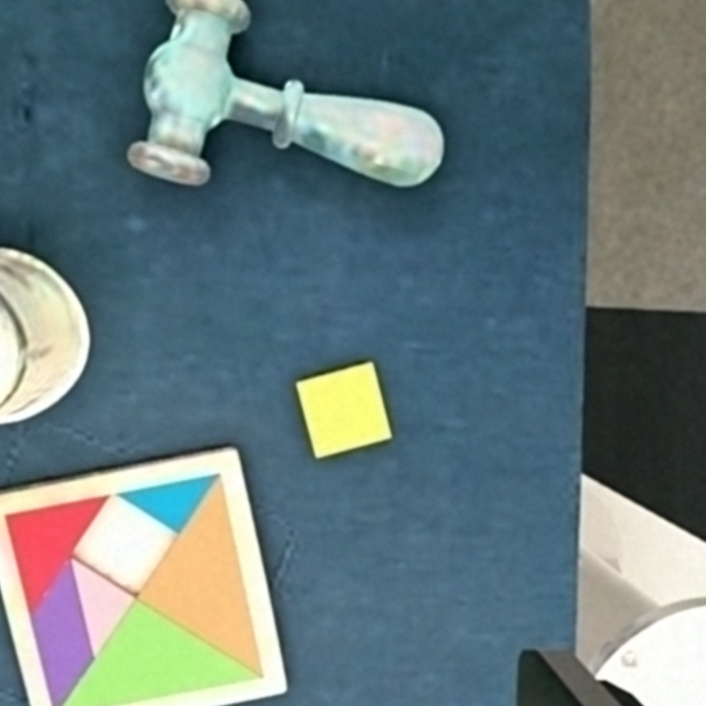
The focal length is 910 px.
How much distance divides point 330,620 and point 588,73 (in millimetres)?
273

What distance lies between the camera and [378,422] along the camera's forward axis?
1.364ft

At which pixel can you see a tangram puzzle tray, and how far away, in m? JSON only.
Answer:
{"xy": [135, 547], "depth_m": 0.411}

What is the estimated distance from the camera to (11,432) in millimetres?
403

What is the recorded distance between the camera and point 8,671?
16.15 inches

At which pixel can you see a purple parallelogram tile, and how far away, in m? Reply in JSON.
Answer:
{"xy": [54, 615], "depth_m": 0.402}

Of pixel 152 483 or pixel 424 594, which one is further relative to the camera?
pixel 424 594

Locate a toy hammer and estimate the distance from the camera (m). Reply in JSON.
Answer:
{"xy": [184, 77], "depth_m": 0.367}

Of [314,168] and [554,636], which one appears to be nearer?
[314,168]

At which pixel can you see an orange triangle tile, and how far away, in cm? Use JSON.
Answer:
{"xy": [207, 566], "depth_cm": 40.9}

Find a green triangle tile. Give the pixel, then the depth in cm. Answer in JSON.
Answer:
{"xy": [151, 660], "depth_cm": 40.9}

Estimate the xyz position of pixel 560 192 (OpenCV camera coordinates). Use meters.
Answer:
(0.091, -0.070, 0.424)

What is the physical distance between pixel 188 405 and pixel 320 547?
91mm

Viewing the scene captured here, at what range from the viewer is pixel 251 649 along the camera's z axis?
41.4 cm

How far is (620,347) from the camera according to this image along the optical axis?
72.4cm

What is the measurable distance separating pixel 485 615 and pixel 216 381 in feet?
0.561

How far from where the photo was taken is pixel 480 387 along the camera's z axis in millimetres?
426

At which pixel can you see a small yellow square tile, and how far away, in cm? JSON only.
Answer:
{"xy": [330, 408], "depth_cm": 41.3}

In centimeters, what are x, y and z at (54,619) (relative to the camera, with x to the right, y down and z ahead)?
(-13.9, 12.3, 40.2)

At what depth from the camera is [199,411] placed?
1.353 ft

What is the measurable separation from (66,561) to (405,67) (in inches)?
10.52

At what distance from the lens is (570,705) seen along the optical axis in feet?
0.394
